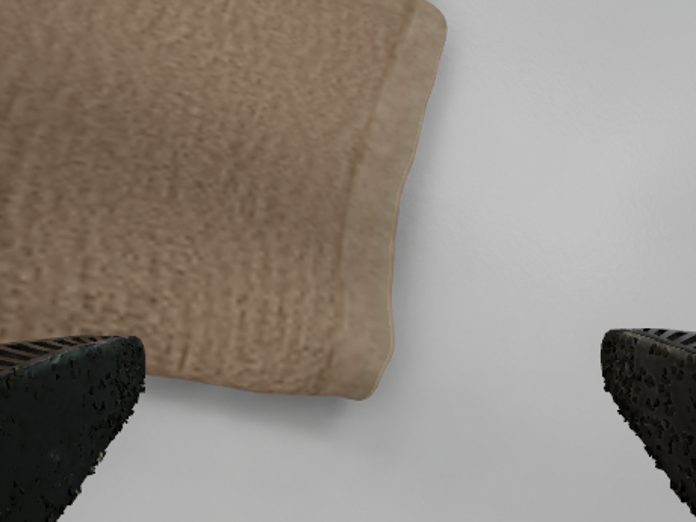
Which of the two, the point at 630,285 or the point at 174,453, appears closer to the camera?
the point at 174,453

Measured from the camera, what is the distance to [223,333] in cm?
20.0

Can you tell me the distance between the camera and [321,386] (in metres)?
0.21

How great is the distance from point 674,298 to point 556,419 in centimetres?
7.6

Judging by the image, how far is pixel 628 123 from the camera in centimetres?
29.9

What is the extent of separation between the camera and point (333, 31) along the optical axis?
0.25 metres

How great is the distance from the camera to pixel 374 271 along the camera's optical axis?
8.46 inches

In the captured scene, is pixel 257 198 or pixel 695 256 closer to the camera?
pixel 257 198

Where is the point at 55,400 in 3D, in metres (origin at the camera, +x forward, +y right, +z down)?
(0.107, -0.042, 0.020)

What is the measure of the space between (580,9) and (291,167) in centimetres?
16.0

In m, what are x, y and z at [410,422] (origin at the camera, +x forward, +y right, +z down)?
(0.230, 0.020, 0.051)

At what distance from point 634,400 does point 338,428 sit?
115 mm

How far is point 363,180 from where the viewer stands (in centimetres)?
22.9

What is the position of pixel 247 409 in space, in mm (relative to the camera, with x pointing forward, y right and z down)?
(213, -29, 43)

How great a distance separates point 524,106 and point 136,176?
0.15m

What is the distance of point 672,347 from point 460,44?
0.19 m

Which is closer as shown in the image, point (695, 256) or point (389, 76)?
point (389, 76)

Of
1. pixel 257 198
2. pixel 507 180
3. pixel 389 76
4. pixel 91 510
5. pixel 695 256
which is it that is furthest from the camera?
pixel 695 256

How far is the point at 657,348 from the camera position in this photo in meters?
0.12

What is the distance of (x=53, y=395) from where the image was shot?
4.20 inches

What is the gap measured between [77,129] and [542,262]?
0.16 meters

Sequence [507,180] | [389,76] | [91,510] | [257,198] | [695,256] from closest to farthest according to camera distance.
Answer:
1. [91,510]
2. [257,198]
3. [389,76]
4. [507,180]
5. [695,256]

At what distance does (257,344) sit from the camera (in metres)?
0.20
